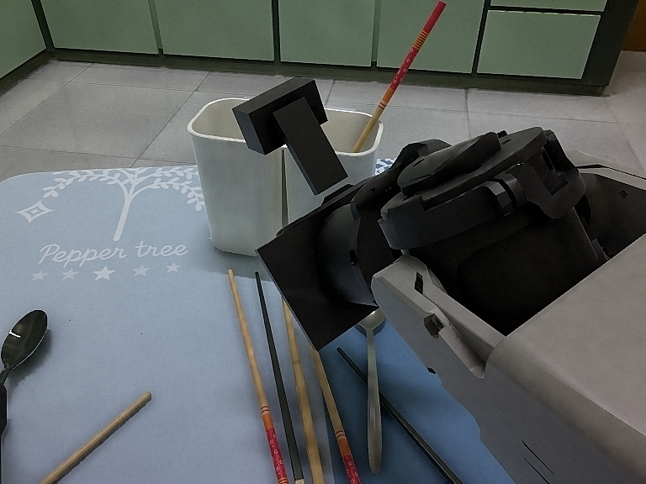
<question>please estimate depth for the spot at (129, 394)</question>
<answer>It's 380 mm away.</answer>
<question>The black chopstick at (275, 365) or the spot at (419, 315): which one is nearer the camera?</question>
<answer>The spot at (419, 315), by the look of it.</answer>
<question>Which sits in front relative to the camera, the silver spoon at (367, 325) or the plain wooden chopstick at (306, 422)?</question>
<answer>The plain wooden chopstick is nearer.</answer>
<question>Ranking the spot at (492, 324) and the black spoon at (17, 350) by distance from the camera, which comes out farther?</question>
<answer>That's the black spoon at (17, 350).</answer>
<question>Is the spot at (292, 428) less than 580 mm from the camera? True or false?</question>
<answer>True</answer>
